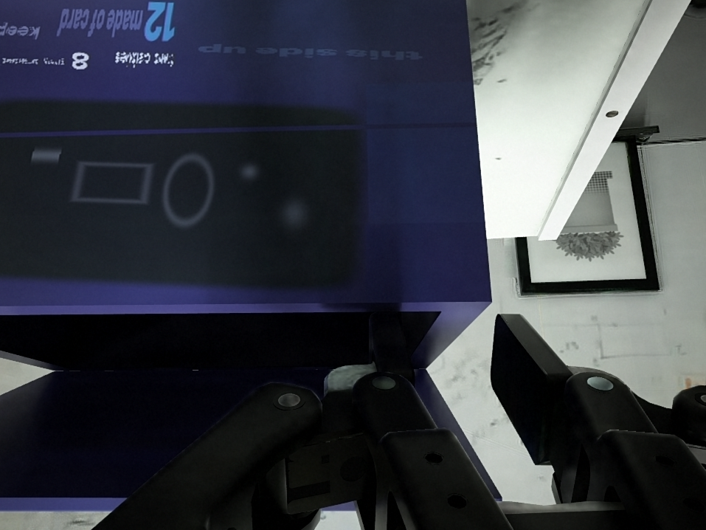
### Which side would I find point column 478, row 81 on relative to my fingers, left or right? Return JSON.
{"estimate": "right"}

### Which side would I find point column 110, row 47 on relative to my fingers, left or right? Return JSON.
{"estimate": "left"}

### Please find the distance between point column 434, row 345 and the gripper's fingertips. Use cm. Return JSON.
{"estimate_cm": 5.0}

### What is the forward (approach-axis) distance from the jaw tips to point column 110, row 47? Use cm. Return JSON.
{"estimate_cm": 3.5}

### In the picture from the camera on the wrist, what's the up/down difference between point column 110, row 47 and the gripper's direction line? Use cm. Return JSON. Count up as positive.
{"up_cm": 7.9}

